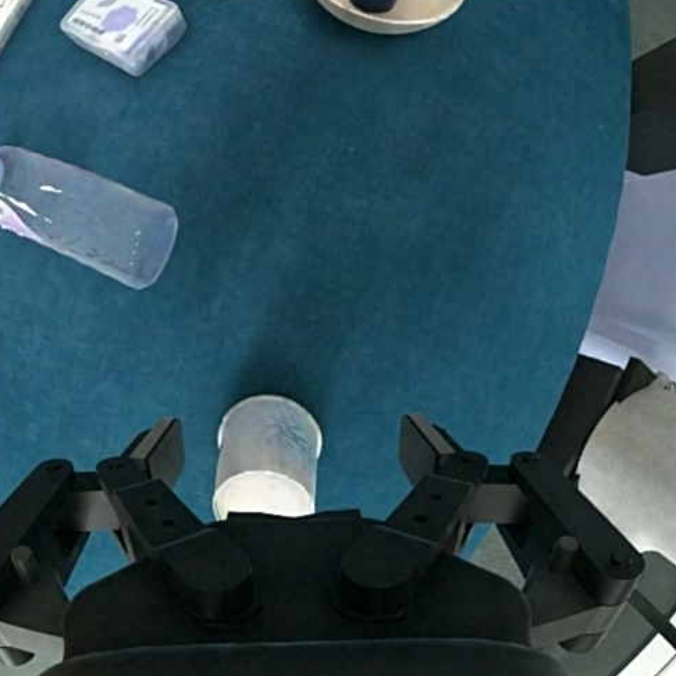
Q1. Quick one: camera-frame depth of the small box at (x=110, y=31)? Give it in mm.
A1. 170 mm

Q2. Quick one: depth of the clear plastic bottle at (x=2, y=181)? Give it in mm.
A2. 157 mm

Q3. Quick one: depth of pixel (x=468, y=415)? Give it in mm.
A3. 287 mm

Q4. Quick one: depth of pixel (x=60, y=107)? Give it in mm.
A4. 201 mm

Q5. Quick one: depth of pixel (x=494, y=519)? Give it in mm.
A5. 100 mm

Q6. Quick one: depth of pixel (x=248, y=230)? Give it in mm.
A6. 240 mm

